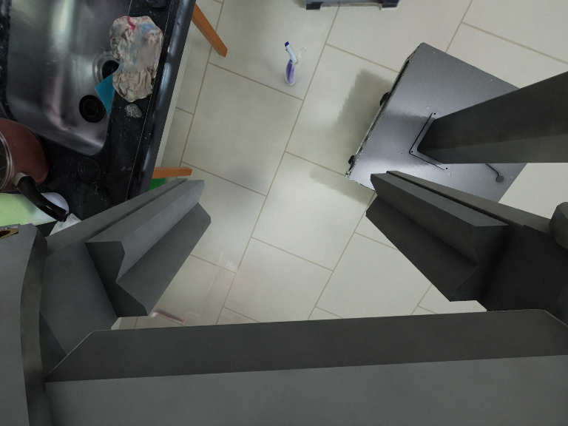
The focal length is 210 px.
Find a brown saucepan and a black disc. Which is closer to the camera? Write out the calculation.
Brown saucepan: at (32, 171), depth ≈ 53.5 cm
Black disc: at (92, 115), depth ≈ 66.4 cm
Comparison: 53.5 < 66.4
Answer: brown saucepan
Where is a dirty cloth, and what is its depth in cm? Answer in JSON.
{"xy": [137, 78], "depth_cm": 48.9}
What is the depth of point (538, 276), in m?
0.041
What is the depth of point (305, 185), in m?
1.386
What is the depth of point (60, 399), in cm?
1.7
